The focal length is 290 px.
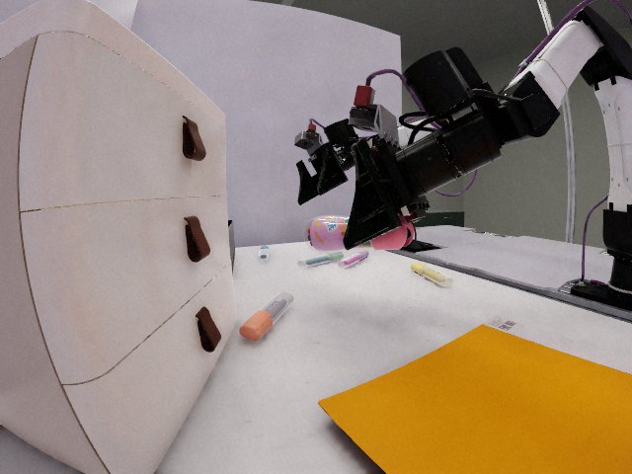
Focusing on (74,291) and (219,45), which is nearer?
(74,291)

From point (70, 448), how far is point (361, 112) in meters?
0.392

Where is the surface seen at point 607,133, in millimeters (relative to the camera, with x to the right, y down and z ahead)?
(431, -152, 255)

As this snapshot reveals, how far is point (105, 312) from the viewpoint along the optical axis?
0.107 m

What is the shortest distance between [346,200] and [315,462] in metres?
0.985

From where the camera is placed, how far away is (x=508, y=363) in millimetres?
187

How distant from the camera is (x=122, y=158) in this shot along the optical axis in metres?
0.122

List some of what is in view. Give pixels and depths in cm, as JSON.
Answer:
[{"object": "yellow marker", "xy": [444, 277], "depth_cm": 43.9}, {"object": "orange capped marker", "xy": [282, 298], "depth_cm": 37.9}, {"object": "pink cylindrical pencil case", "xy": [317, 232], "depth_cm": 36.2}]

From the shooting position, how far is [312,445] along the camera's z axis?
5.96 inches

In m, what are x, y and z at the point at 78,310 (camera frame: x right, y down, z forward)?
(-0.100, 0.031, 0.091)

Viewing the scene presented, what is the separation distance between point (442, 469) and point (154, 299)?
186 millimetres

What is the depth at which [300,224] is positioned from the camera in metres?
1.013

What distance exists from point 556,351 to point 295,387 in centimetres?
23.7

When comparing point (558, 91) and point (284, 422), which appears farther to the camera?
point (558, 91)

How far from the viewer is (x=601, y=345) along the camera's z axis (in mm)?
193

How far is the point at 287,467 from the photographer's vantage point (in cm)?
13.3

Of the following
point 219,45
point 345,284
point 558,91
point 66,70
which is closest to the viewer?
point 66,70

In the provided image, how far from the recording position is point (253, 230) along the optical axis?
0.946m
